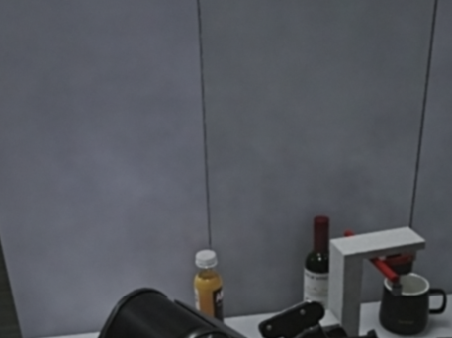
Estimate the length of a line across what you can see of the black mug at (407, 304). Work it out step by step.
Actual size ≈ 12.2 cm
Opposite edges: (380, 300), (444, 310)
Apparent size = √((444 − 380)² + (310 − 300)²) = 65 px
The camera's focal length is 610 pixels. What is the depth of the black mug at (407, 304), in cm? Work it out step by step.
Depth = focal length × actual size ÷ apparent size = 610 × 12.2 ÷ 65 = 114.5 cm
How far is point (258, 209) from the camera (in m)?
1.192
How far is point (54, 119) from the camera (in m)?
1.088
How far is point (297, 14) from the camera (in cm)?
103.7
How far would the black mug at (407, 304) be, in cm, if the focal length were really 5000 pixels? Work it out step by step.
Depth = focal length × actual size ÷ apparent size = 5000 × 12.2 ÷ 65 = 938.5 cm
